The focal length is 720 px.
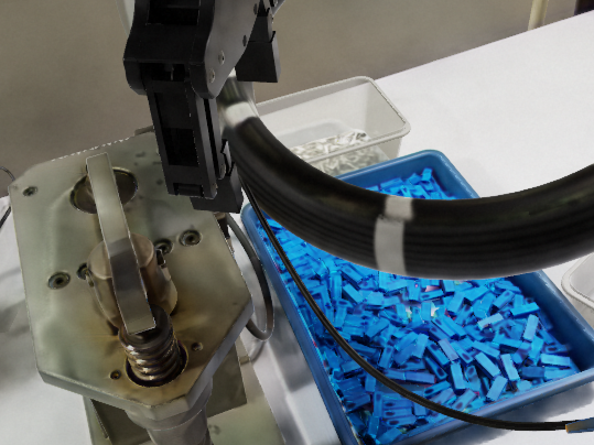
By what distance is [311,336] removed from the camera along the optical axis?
0.68m

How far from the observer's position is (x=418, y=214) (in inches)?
13.66

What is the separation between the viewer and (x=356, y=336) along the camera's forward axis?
0.67 meters

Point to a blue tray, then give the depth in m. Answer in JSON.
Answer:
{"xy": [579, 329], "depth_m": 0.636}

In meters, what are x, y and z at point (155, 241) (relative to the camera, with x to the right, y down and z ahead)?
(-0.096, 0.013, 0.488)

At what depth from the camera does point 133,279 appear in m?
0.39

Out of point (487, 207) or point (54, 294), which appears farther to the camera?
point (54, 294)

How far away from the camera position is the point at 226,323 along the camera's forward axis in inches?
17.08

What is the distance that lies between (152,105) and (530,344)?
0.52 m

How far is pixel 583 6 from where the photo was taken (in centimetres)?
114.5

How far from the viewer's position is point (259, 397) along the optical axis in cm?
63.4

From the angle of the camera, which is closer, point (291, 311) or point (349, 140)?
point (291, 311)

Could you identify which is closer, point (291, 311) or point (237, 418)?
point (237, 418)

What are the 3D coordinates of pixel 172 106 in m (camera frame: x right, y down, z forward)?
(-0.037, -0.034, 0.213)

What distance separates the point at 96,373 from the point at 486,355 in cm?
36.7

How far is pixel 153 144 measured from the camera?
56.6 cm

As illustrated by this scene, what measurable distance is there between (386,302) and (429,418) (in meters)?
0.13

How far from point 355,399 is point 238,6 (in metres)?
0.47
